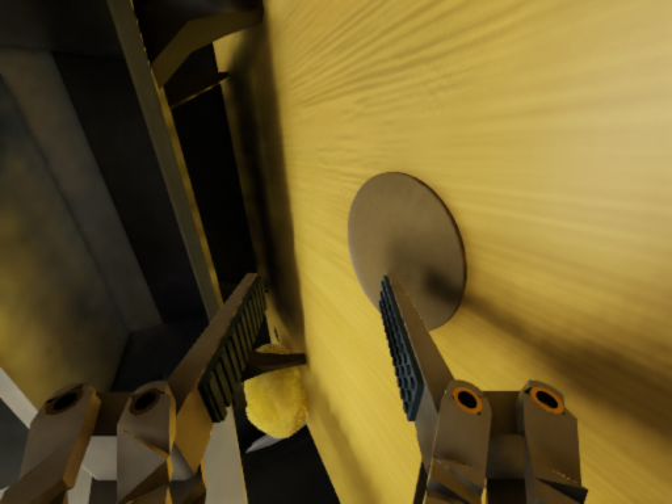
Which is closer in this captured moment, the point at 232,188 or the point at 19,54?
the point at 19,54

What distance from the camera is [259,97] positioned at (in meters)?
0.319

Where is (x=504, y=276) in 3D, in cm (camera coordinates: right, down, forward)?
(6.8, 1.0, 9.6)

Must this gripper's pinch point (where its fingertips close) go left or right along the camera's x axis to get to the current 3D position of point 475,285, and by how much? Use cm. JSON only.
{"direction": "right", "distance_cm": 7.0}

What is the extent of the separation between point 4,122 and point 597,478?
63.0 centimetres

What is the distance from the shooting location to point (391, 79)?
122 mm

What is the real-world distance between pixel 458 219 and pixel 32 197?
0.528 metres

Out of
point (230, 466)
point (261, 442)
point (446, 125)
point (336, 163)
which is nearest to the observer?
point (446, 125)

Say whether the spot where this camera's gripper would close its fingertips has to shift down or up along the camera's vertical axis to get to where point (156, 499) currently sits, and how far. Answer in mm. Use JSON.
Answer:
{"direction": "down", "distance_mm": 25}

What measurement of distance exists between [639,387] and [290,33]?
0.958ft

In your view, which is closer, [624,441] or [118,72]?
[624,441]

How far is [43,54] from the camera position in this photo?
0.343 metres

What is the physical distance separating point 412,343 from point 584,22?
0.100 m

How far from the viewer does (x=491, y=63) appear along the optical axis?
8.3cm

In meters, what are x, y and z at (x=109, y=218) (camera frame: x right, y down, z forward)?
(-0.418, -0.062, 0.439)

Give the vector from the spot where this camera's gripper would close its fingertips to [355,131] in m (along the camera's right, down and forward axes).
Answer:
(0.019, -0.097, 0.037)

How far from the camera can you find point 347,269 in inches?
8.39

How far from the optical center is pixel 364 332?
0.212m

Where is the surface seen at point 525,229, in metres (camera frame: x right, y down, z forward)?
(0.068, -0.008, 0.086)

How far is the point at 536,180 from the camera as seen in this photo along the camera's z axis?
8.0 centimetres

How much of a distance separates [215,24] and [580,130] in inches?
11.51

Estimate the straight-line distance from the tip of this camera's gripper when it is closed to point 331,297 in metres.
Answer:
0.143

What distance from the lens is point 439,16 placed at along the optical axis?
0.311 feet

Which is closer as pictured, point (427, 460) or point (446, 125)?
point (427, 460)

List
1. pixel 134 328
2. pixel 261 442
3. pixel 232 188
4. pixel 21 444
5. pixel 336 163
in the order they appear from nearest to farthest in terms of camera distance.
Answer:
pixel 336 163 < pixel 21 444 < pixel 134 328 < pixel 232 188 < pixel 261 442

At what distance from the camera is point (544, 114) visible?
7.4 centimetres

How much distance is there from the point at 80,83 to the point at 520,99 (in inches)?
22.70
